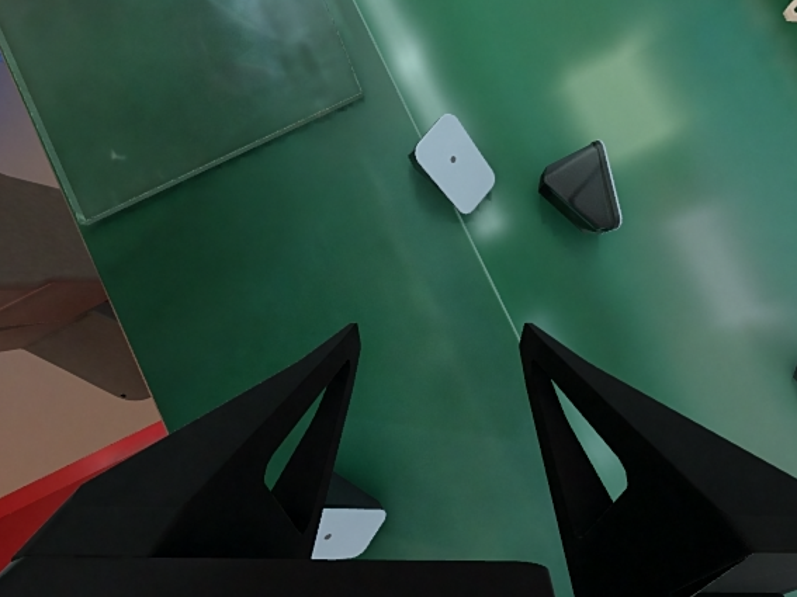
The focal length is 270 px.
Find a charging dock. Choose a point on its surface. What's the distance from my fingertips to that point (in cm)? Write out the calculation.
Where the fingertips would meet: at (440, 336), depth ≈ 11.4 cm
Charging dock: at (444, 162), depth ≈ 20.6 cm
Ahead = object depth - fingertip depth = 20.6 - 11.4 = 9.2 cm
Right of the fingertips ≈ 0.4 cm
Down from the fingertips ≈ -11.1 cm
Total distance = √(ahead² + right² + down²) = √(9.2² + 0.4² + (-11.1)²) = 14.4 cm
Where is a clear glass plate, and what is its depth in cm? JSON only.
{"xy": [131, 62], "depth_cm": 23.8}
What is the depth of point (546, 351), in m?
0.09
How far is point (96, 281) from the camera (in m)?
0.41
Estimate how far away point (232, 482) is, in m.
0.05
